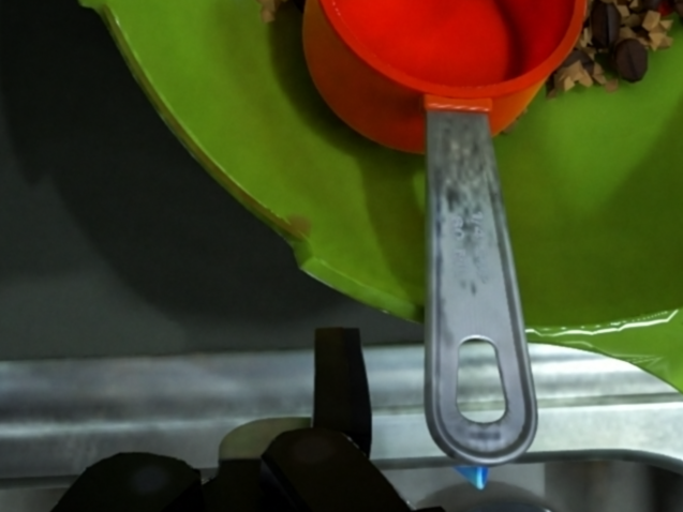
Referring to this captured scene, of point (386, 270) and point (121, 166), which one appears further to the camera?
point (121, 166)

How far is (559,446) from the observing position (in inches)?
12.23

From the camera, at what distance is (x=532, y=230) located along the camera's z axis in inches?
9.63

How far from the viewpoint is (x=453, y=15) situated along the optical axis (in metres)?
0.257

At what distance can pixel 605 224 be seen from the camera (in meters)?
0.243

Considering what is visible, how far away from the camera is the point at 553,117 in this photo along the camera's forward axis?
10.38 inches

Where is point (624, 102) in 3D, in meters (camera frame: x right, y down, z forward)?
(0.071, -0.039, 0.261)

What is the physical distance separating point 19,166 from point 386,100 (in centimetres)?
11.8

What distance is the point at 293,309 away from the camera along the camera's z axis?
29.9 centimetres

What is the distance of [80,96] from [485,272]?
0.135 m

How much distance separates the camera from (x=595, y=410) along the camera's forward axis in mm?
307

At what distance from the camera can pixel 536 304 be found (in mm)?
218

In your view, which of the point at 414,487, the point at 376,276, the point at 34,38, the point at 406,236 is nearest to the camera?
the point at 376,276

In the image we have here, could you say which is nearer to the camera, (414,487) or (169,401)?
(169,401)

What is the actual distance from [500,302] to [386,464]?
12.8cm

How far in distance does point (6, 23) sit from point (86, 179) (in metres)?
0.046

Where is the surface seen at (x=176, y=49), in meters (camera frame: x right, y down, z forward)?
(-0.035, -0.044, 0.221)
